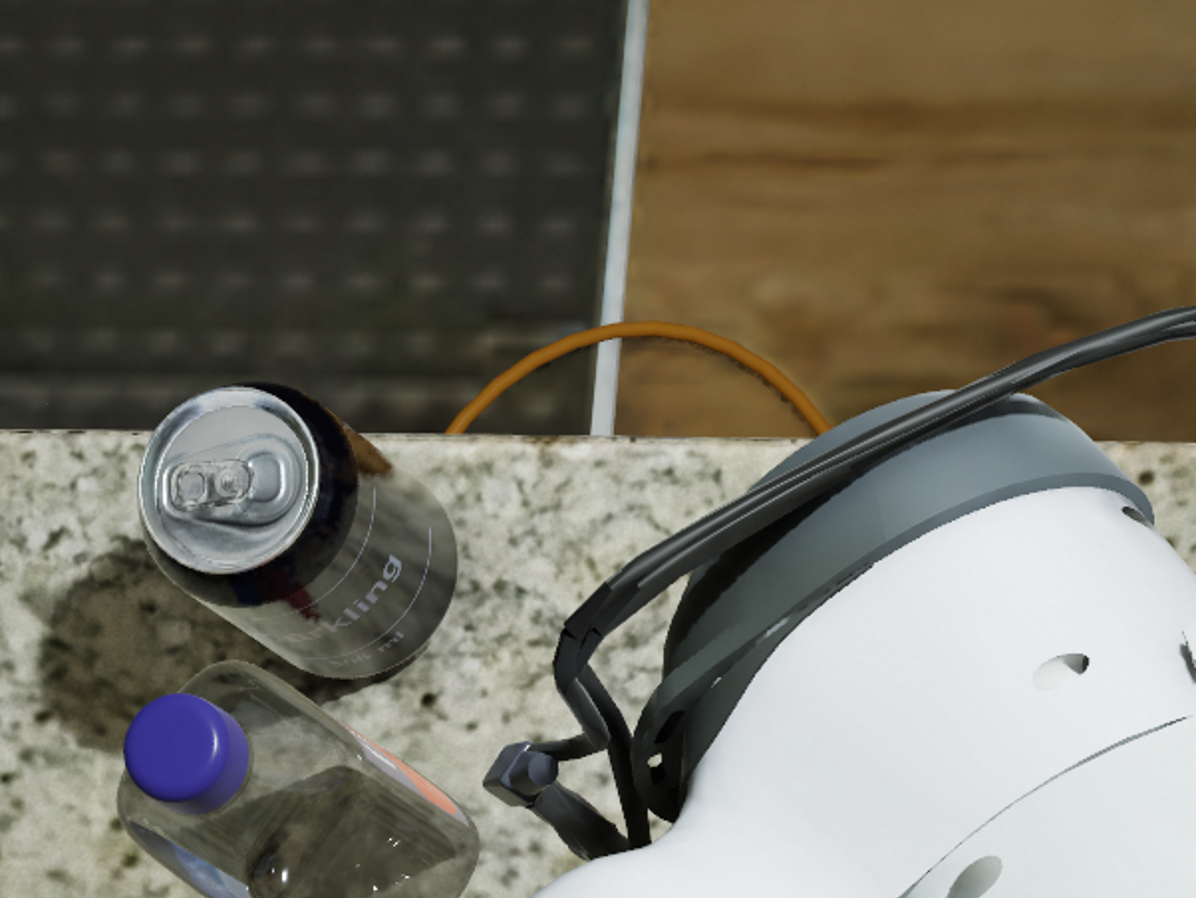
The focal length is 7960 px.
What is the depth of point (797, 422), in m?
3.24
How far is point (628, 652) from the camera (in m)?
2.33
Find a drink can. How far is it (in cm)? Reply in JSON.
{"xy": [332, 551], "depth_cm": 225.2}
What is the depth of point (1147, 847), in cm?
160.5
